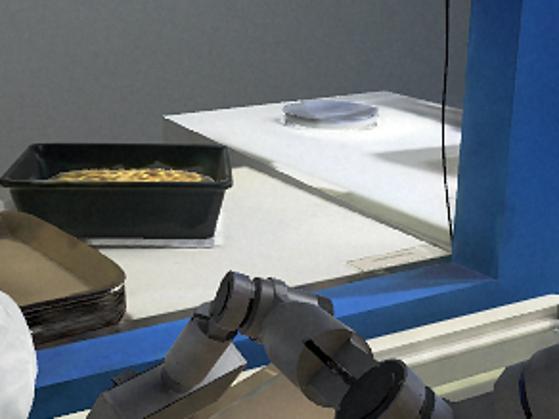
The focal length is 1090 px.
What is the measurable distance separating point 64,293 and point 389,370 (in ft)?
2.778

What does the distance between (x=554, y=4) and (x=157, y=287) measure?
699 mm

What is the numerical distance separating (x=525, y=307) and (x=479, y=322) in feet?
0.329

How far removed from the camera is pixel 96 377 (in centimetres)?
128.5

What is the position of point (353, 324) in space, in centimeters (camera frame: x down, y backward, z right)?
(15.8, -149.5, 10.1)

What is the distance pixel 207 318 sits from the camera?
98.4 cm

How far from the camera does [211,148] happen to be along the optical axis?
2040 millimetres

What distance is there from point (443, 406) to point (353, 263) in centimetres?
102.7

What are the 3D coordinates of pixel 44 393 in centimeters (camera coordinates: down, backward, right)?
(21.4, -125.1, -27.3)

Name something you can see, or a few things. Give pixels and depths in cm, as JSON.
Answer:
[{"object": "round dish", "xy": [343, 111], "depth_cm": 289.4}]

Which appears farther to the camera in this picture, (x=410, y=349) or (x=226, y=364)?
(x=410, y=349)

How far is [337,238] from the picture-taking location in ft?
6.083

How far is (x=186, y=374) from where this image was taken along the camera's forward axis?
100.8cm

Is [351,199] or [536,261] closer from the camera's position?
[536,261]

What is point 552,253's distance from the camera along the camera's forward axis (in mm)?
1689

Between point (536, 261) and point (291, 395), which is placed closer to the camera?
point (291, 395)

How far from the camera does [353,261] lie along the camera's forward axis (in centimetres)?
173.8

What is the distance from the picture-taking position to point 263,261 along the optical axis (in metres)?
1.733
